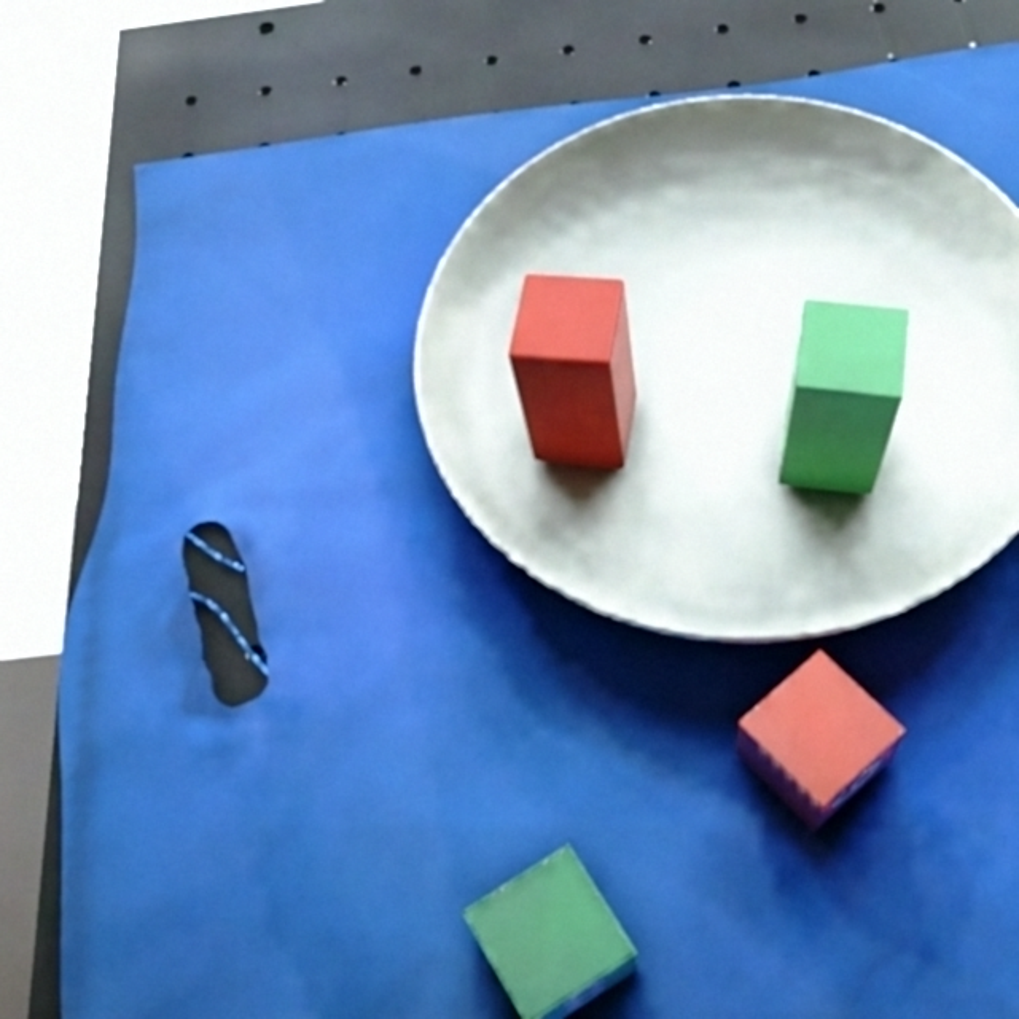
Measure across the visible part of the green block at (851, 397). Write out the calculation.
Physical size ≈ 3.3 cm
Edges: (788, 390), (901, 403)
Size in pixels = √((901 − 788)² + (403 − 390)²) = 114 px
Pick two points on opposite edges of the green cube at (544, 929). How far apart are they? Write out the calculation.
Physical size ≈ 3.8 cm
Edges: (513, 879), (590, 1001)
Size in pixels = √((590 − 513)² + (1001 − 879)²) = 144 px
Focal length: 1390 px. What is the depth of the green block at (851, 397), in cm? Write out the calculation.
Depth = focal length × physical size / size in pixels = 1390 × 3.3 / 114 = 40.2 cm
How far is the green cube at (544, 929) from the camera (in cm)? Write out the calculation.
Depth = focal length × physical size / size in pixels = 1390 × 3.8 / 144 = 36.7 cm
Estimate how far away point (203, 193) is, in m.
0.509
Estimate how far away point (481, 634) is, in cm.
41.3
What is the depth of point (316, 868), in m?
0.385
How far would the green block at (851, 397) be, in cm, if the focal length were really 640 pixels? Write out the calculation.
Depth = focal length × physical size / size in pixels = 640 × 3.3 / 114 = 18.5 cm
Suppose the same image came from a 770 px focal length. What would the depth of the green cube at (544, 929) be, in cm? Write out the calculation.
Depth = focal length × physical size / size in pixels = 770 × 3.8 / 144 = 20.3 cm
